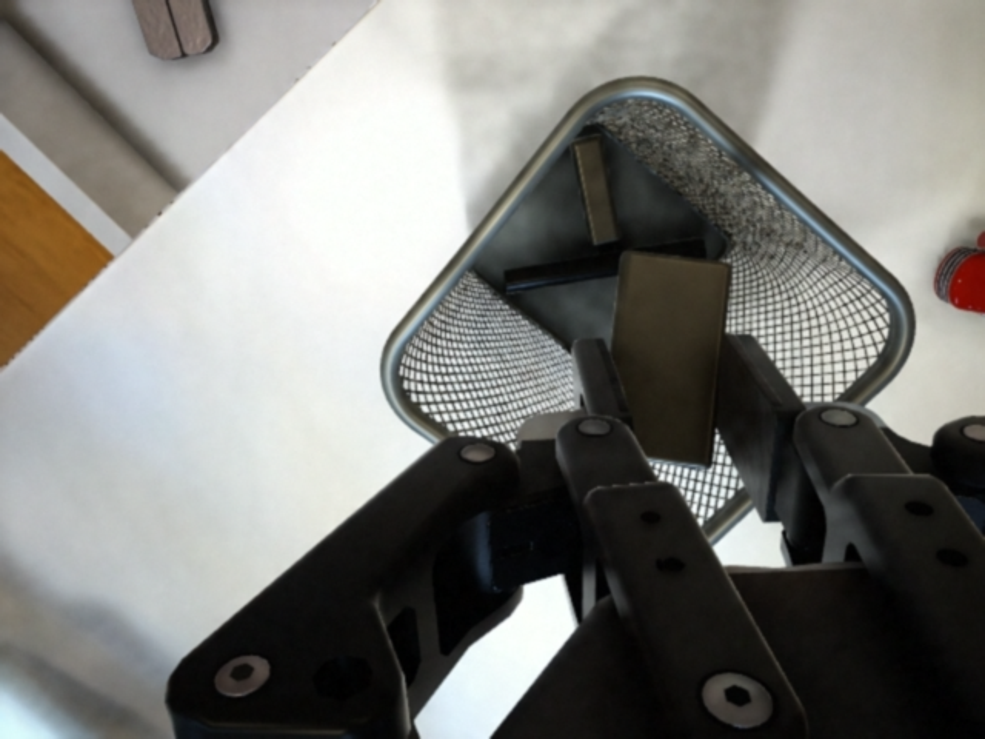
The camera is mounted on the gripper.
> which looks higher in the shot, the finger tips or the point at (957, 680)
The finger tips are higher in the shot.
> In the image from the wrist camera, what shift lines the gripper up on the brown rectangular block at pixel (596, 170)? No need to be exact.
0 centimetres left and 2 centimetres up should do it.
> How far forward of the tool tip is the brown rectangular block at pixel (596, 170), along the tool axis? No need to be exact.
12 centimetres from the fingertips.
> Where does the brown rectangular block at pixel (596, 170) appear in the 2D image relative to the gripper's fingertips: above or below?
The brown rectangular block at pixel (596, 170) appears above the gripper's fingertips in the 2D image.
